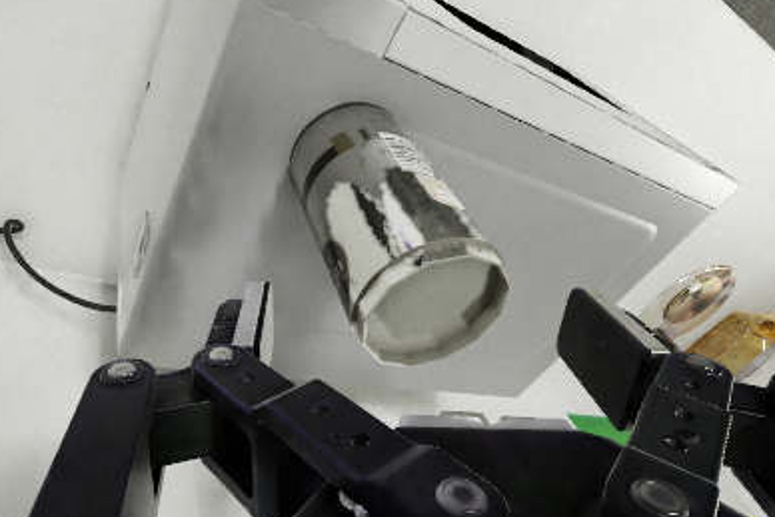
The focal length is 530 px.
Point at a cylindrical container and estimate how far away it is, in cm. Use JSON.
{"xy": [380, 220], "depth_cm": 22.5}
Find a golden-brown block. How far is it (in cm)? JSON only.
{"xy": [740, 328], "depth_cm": 112.0}
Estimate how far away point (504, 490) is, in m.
0.080
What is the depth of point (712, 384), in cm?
10.5
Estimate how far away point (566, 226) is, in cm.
41.2
